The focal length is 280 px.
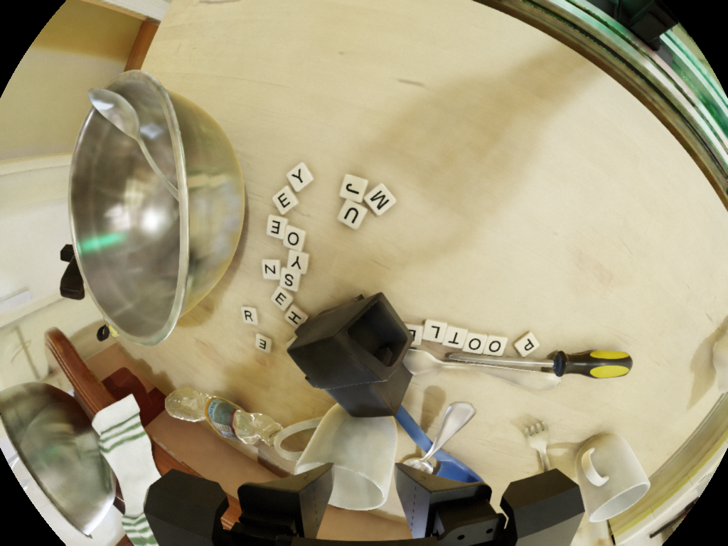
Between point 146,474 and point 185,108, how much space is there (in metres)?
0.36

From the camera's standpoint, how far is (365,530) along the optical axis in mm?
354

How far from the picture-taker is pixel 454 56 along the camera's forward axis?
0.17m

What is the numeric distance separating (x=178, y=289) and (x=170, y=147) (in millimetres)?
195

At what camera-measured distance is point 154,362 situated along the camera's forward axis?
0.36 metres

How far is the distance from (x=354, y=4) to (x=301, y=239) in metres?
0.22

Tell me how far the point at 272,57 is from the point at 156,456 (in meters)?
0.43

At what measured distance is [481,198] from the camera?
194 millimetres

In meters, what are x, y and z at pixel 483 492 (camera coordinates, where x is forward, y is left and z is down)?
(0.087, -0.052, 0.095)

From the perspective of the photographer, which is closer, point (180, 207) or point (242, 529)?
point (242, 529)

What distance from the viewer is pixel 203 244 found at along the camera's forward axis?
0.491 feet

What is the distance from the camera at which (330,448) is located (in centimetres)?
19.0

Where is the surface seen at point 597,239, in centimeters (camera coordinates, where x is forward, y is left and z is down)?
(17.6, -19.8, -2.9)

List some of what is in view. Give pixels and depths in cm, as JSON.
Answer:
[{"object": "metal spoon", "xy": [447, 431], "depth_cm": 21.8}, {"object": "white mug", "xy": [596, 462], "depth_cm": 18.5}, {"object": "black block", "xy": [367, 333], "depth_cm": 20.8}, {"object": "empty crumpled plastic bottle", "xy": [225, 421], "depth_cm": 27.5}, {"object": "large steel bowl", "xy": [86, 420], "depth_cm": 20.9}]

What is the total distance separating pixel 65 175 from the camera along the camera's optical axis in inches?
29.10

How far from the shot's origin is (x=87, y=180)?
0.17 metres

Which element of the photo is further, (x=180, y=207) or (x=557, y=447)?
(x=557, y=447)
